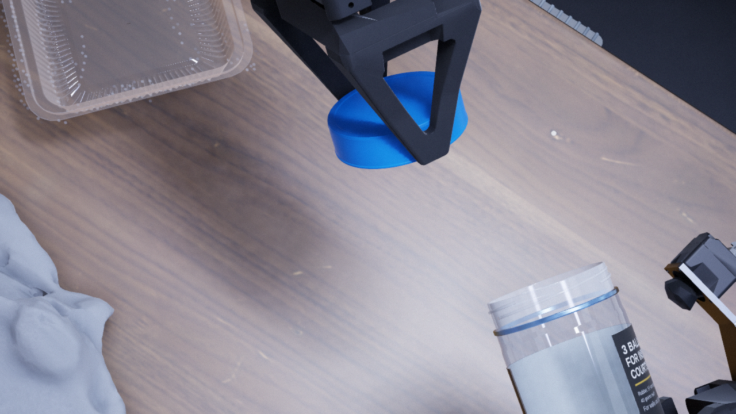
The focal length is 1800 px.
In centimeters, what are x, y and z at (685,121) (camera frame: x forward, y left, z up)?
(110.0, -19.4, 5.3)

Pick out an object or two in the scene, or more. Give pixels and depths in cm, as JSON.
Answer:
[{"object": "bottle", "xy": [581, 371], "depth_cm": 82.3}]

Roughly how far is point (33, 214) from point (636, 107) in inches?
14.62

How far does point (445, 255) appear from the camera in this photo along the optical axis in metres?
1.075

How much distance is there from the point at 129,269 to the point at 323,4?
1.205 feet

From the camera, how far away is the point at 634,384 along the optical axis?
83.0cm

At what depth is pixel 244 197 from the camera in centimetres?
108.3

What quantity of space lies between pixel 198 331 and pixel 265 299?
0.044m

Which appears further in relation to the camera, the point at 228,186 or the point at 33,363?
the point at 228,186

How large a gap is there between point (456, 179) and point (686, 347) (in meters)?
0.170

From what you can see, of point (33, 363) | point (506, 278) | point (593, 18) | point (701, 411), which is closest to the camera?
point (701, 411)

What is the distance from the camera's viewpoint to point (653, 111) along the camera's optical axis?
1.101 m

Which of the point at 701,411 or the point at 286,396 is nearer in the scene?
the point at 701,411

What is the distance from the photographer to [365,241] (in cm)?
107.7

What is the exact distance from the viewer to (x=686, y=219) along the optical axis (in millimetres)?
1084

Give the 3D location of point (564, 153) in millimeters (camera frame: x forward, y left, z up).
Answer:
(1093, -120, 32)

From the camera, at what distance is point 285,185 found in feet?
3.561

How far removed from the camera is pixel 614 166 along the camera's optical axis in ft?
3.582
